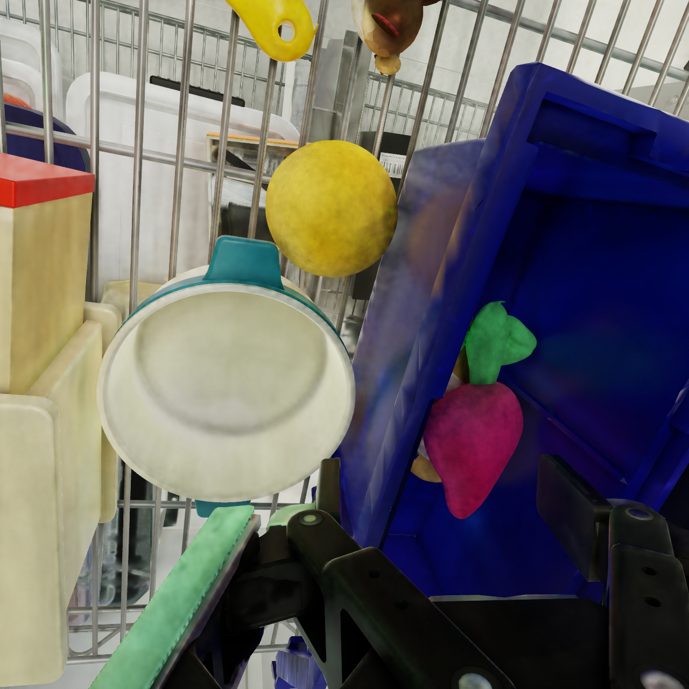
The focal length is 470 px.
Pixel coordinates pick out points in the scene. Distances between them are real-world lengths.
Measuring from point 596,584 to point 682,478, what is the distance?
66 millimetres

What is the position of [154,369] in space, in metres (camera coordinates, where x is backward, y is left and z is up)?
(-0.276, 0.113, -0.015)

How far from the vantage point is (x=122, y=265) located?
0.65 meters

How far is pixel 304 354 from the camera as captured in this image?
29.2 centimetres

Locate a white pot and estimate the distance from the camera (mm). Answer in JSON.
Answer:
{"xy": [220, 347], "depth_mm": 279}

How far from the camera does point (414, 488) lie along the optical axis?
352 mm

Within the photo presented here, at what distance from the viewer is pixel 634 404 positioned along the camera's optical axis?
8.45 inches

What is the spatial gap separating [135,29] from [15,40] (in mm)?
334

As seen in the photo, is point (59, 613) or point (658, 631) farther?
point (59, 613)

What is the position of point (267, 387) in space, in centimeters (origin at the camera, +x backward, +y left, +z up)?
(-29.6, 4.9, -2.7)

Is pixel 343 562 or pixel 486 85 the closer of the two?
pixel 343 562

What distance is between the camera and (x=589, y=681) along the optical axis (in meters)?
0.07

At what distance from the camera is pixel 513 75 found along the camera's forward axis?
0.437 feet

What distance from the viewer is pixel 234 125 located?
1.991ft

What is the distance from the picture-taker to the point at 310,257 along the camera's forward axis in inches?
8.47

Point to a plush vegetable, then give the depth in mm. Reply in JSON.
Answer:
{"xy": [483, 428], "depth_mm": 236}

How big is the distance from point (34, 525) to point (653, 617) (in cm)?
20.1

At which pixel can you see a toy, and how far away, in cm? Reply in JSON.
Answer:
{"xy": [267, 24], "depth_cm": 20.8}

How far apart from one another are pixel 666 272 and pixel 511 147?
0.12m

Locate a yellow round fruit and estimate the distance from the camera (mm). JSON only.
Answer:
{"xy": [344, 205], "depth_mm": 202}

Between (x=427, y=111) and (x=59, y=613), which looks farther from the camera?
(x=427, y=111)
